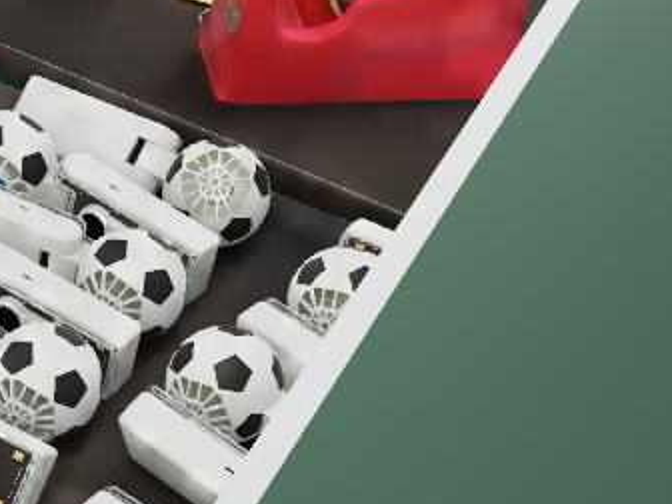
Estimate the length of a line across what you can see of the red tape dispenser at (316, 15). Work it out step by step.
True size ≈ 20.9 cm
Endpoints: (204, 18), (525, 12)
Size in pixels = sqrt((525 - 204)^2 + (18 - 12)^2) = 321 px
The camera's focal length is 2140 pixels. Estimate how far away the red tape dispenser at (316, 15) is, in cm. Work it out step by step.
Distance = focal length * true size / size in pixels = 2140 * 20.9 / 321 = 139.3 cm
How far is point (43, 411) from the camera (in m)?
1.142
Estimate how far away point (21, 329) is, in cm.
114.7
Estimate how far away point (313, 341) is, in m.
1.176
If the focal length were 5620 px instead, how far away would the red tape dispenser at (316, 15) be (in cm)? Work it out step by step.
Distance = focal length * true size / size in pixels = 5620 * 20.9 / 321 = 365.9 cm
